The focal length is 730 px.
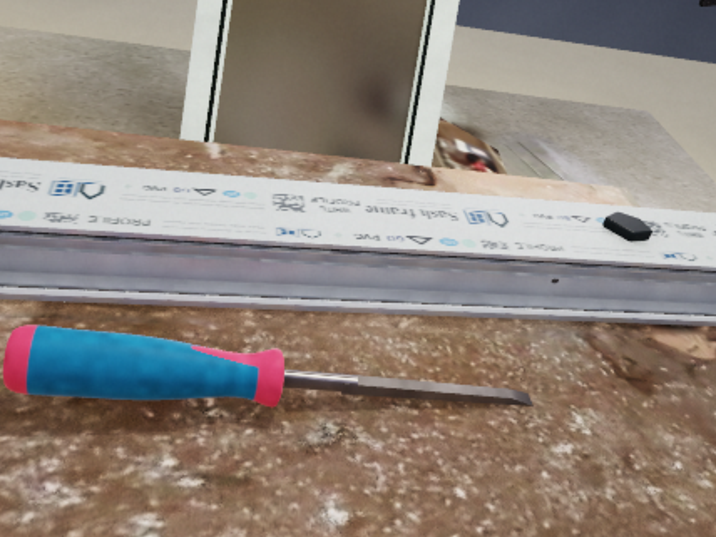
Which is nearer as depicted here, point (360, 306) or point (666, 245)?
point (360, 306)

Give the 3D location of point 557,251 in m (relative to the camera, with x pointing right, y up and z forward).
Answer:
(0.126, 0.011, 0.457)

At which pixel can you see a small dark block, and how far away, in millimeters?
(626, 225), 484 millimeters

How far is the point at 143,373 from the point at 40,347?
4.5cm

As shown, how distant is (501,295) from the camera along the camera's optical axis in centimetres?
46.5

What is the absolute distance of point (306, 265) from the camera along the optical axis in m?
0.43

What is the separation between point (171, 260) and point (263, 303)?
58mm

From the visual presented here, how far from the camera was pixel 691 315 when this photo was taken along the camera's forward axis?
0.49 metres

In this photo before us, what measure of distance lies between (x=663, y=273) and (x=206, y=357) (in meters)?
0.30

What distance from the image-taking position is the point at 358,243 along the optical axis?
42.7 cm

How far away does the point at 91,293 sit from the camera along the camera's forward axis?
1.321 ft

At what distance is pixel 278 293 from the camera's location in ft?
1.41

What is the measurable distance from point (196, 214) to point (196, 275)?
0.04m

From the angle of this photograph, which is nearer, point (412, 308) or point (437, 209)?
point (412, 308)

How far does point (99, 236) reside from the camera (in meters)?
0.40

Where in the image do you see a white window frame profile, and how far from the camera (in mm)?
(101, 250), 405 mm

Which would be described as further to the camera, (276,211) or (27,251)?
(276,211)

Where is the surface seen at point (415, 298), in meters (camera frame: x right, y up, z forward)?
(0.036, -0.019, 0.447)

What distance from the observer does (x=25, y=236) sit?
1.281 ft
